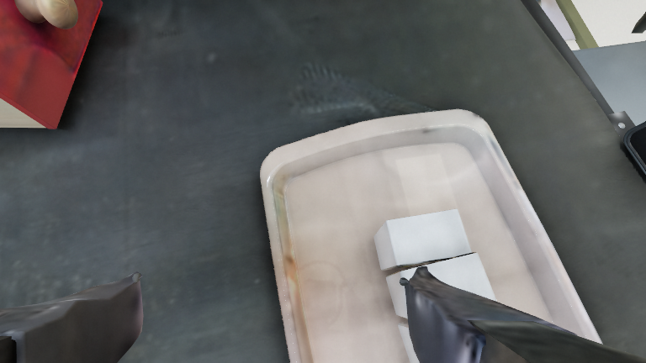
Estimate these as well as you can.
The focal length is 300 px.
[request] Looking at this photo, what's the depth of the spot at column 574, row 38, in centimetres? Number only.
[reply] 121.2
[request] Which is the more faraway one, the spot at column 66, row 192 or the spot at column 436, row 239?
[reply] spot at column 66, row 192
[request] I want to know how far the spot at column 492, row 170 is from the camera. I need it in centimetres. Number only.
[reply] 18.2
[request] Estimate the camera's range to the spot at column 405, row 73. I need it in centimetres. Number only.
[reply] 22.0
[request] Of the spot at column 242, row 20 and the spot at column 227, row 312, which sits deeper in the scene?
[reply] spot at column 242, row 20
